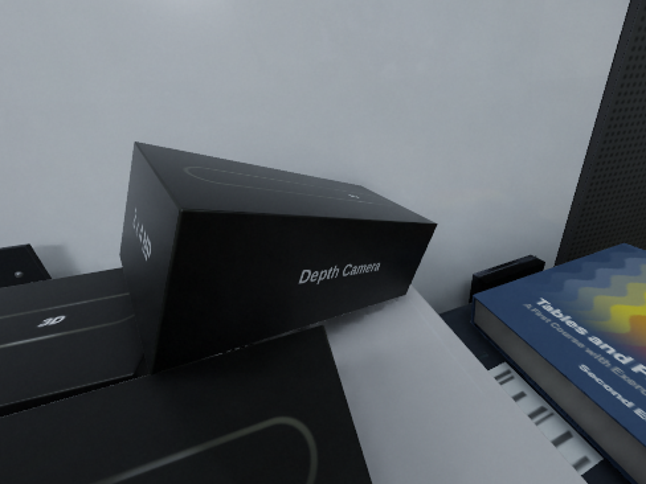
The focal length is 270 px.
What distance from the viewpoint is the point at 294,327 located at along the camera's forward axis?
0.565 feet

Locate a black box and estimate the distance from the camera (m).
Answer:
(187, 261), 0.110 m

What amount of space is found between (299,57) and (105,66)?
0.155 meters

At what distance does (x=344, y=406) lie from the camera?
102 millimetres

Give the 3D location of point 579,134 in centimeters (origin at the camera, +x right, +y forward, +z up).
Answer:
(33.6, 30.8, 14.2)

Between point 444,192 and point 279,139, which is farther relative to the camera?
point 444,192

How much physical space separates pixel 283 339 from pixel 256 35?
0.802 ft

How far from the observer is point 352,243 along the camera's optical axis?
168 millimetres

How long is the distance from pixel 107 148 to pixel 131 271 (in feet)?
0.531

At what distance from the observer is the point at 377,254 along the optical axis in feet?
0.629

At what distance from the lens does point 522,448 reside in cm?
14.4

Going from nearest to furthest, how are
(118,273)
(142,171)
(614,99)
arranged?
(142,171) → (118,273) → (614,99)

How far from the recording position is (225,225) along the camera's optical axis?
11.1 cm

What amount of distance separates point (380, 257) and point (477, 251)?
25.4cm

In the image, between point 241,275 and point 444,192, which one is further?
point 444,192

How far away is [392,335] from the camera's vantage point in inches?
8.68

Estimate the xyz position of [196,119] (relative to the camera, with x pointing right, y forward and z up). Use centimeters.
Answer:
(-11.2, 25.2, 11.3)

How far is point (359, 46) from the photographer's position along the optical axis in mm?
237
